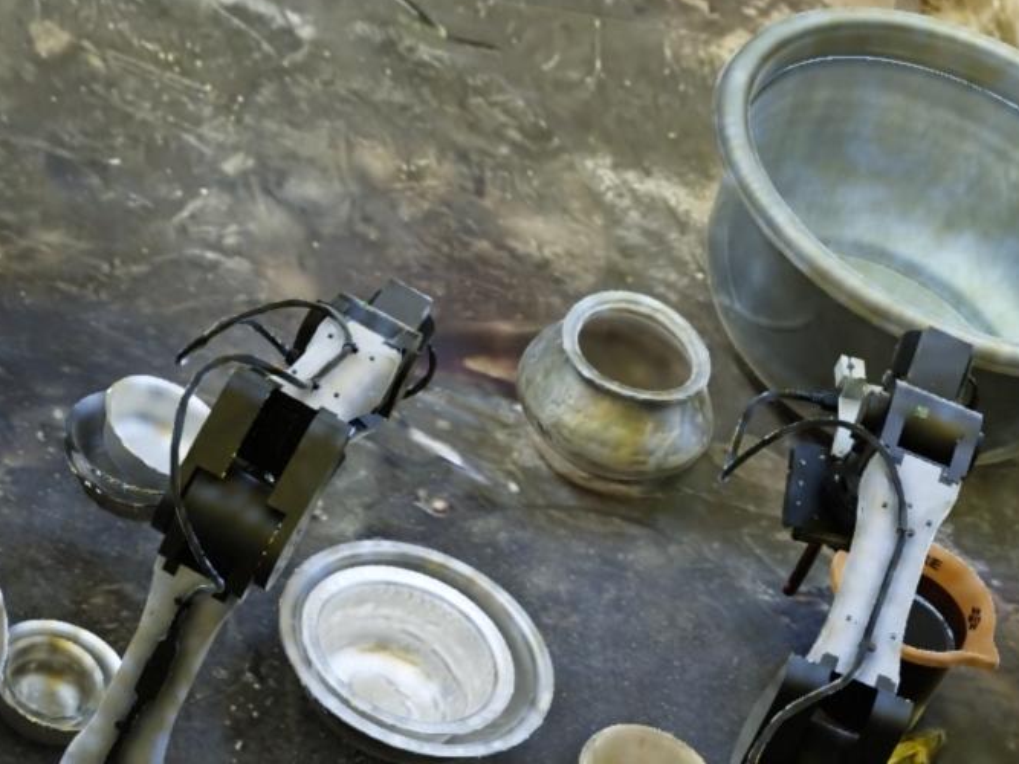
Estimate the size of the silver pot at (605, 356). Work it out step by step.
Real size ≈ 16.1 cm
Edges: (516, 391), (707, 380)
Size in the image = √((707 − 516)² + (391 − 380)²) = 191 px
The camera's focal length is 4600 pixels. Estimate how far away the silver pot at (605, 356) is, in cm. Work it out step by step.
Depth = focal length × real size / size in the image = 4600 × 16.1 / 191 = 387.7 cm
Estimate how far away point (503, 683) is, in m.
3.580
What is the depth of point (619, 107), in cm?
431.7
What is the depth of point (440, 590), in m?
3.632
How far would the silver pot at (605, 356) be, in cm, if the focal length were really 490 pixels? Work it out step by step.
Depth = focal length × real size / size in the image = 490 × 16.1 / 191 = 41.3 cm
